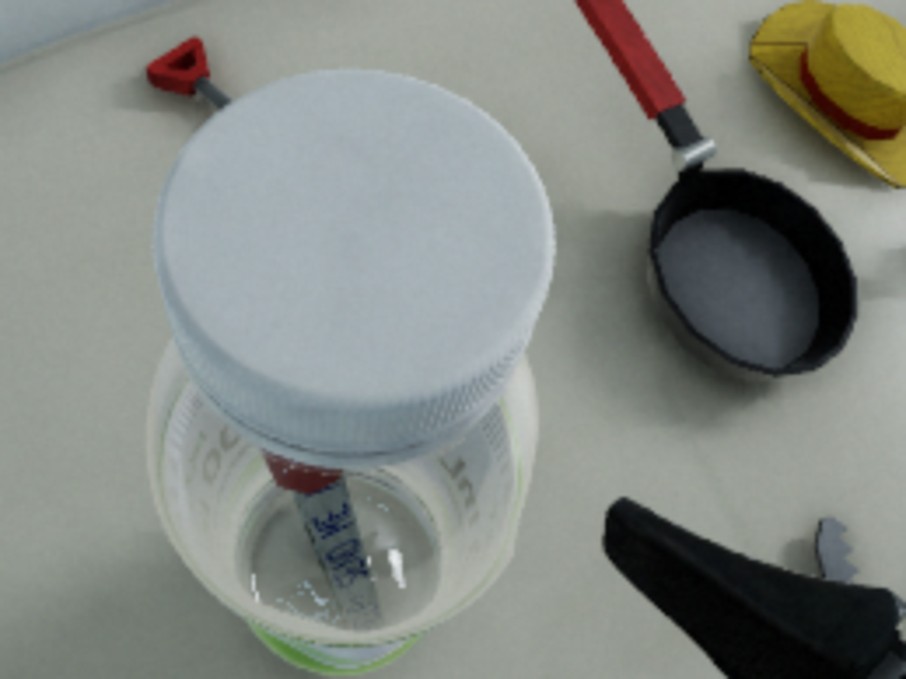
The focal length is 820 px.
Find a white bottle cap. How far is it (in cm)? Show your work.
Location: (400, 243)
Edges: (154, 260), (552, 260)
Size in pixels = 552 - 154 = 398 px
True size ≈ 3.7 cm
Depth = focal length × true size / size in pixels = 820 × 3.7 / 398 = 7.6 cm
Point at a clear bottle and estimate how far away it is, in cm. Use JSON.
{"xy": [316, 547], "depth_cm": 10.2}
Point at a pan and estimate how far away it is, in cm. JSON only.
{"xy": [750, 281], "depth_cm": 35.3}
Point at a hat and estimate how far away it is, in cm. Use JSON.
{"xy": [858, 85], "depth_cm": 38.5}
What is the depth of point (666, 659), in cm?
27.6
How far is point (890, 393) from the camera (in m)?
0.341
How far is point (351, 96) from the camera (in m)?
0.083
